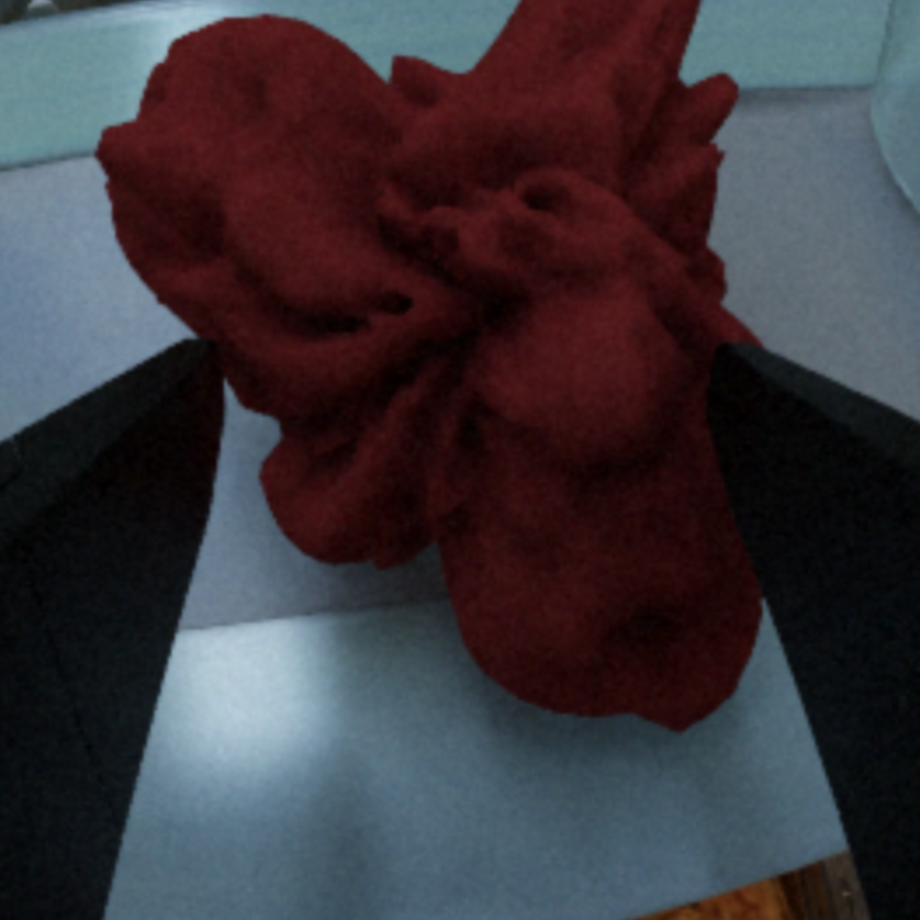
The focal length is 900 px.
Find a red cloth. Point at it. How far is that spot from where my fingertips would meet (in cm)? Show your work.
Where the fingertips would meet: pixel (471, 381), depth: about 10.9 cm
Red cloth: pixel (327, 215), depth: about 12.1 cm
Ahead = object depth - fingertip depth = 12.1 - 10.9 = 1.2 cm
Right of the fingertips: about -1.9 cm
Down from the fingertips: about -2.2 cm
Distance = sqrt(ahead^2 + right^2 + down^2) = sqrt(1.2^2 + (-1.9)^2 + (-2.2)^2) = 3.1 cm
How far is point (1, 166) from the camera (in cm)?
22.9
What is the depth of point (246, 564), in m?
0.175
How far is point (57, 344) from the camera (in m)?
0.200
